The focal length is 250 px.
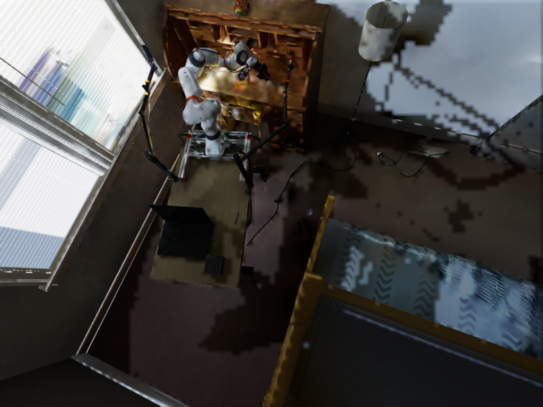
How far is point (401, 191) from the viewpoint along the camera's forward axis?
2.40m

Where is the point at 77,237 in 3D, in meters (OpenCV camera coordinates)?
(-1.419, 0.250, 1.798)

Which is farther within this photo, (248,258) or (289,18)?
(248,258)

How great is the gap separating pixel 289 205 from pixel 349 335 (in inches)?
72.05

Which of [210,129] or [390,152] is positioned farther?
[390,152]

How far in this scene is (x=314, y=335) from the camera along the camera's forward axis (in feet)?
2.26

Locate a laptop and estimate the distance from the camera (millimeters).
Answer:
(185,230), 1722 millimeters

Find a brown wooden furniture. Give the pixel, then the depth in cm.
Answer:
(221, 23), 183.2 cm

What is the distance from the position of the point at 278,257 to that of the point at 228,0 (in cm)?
212.0

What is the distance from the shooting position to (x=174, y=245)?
169.5 centimetres

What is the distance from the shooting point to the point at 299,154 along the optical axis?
2.65 m

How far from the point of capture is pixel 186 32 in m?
2.16

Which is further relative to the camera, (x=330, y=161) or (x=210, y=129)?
(x=330, y=161)

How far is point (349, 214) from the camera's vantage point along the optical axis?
2.38 m

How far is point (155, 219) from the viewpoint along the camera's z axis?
2.59m

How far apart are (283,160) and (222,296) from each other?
1495 mm

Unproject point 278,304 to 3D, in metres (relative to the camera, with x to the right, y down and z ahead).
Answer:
(0.059, 0.905, 2.200)

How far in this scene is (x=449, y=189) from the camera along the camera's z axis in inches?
92.73

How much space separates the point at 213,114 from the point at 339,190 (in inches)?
56.96
